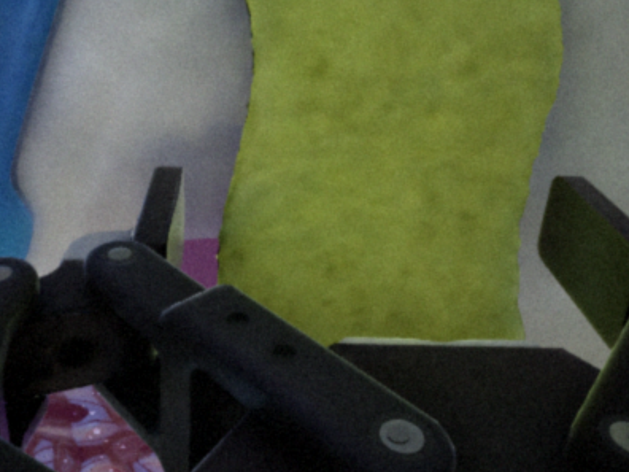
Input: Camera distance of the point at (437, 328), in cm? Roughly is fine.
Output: I'd say 16 cm.
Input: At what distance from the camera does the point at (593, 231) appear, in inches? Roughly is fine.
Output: The depth is 6 in.
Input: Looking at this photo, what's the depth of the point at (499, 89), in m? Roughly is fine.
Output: 0.16 m from the camera.
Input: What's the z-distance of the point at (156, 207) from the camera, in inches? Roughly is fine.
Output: 5 in from the camera.
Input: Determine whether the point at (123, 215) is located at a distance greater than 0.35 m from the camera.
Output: nope
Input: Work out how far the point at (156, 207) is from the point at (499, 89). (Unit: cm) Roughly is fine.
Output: About 8 cm, straight-line.
